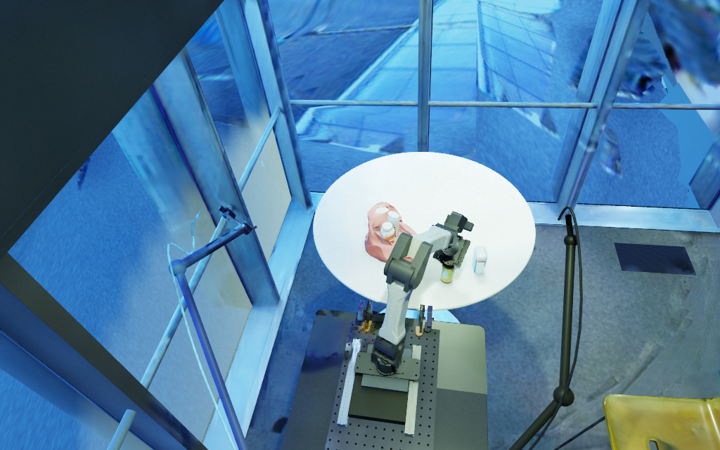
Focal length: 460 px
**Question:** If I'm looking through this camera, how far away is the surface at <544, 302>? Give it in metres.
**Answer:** 2.79 metres.

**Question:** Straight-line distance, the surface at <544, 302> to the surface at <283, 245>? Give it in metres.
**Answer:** 1.78 metres.

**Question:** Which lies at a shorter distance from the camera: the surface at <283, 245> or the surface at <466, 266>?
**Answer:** The surface at <466, 266>.

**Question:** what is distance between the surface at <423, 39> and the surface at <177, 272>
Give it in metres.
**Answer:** 1.78 metres.

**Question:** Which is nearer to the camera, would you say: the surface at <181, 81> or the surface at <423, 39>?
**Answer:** The surface at <181, 81>.

